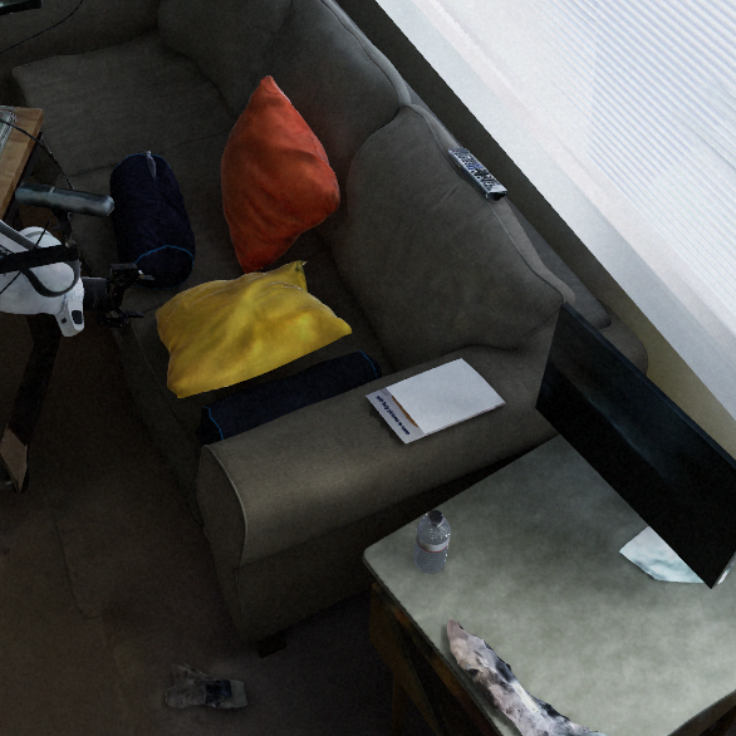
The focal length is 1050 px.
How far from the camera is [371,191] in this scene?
243.7cm

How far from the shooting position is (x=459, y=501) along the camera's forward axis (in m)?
2.12

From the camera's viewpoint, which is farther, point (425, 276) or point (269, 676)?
point (269, 676)

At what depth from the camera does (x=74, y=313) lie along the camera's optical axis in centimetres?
219.0

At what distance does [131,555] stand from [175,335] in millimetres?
688

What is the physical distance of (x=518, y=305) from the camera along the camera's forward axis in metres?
2.11

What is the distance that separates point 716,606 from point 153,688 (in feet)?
4.30

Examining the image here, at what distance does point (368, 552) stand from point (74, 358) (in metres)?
1.46

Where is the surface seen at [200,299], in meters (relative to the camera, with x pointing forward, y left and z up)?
(2.389, 0.382, 0.156)

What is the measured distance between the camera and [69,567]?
2697mm

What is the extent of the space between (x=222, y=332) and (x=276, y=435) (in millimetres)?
351

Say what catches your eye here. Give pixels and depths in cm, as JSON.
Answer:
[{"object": "magazine", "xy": [454, 381], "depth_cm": 210.7}, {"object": "flat screen", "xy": [729, 503], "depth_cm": 168.1}, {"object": "dark blue bolster pillow", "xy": [161, 221], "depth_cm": 259.5}, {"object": "orange pillow", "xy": [285, 166], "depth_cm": 253.7}, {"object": "yellow pillow", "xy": [270, 329], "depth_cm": 226.3}, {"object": "cushion", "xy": [469, 266], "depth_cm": 220.2}]

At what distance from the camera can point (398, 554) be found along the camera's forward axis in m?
2.04

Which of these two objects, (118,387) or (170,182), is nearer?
(170,182)

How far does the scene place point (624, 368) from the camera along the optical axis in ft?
5.73

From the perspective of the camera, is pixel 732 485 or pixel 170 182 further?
pixel 170 182

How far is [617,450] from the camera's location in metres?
1.89

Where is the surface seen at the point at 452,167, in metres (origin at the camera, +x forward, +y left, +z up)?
(2.326, -0.190, 0.449)
